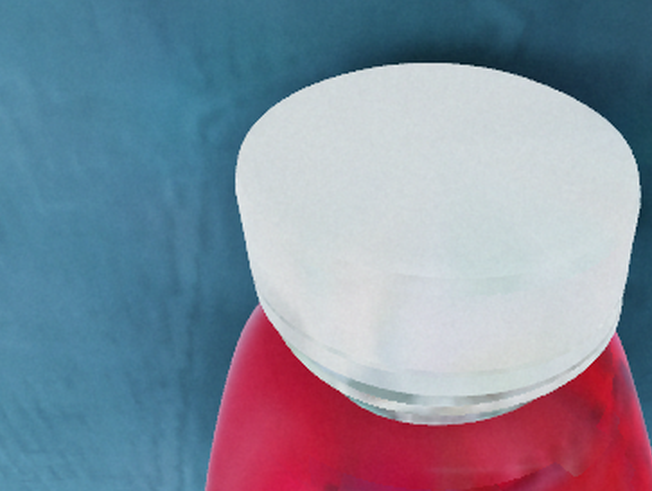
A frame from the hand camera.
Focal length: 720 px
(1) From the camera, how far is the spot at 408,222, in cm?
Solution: ~6.4 cm
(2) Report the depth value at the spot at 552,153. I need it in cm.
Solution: ~7.1 cm
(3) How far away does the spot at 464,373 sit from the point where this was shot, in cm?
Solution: ~6.4 cm
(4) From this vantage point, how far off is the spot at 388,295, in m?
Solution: ~0.061 m
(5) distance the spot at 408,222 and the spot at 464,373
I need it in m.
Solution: ~0.015 m
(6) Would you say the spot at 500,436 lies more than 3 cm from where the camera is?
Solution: yes
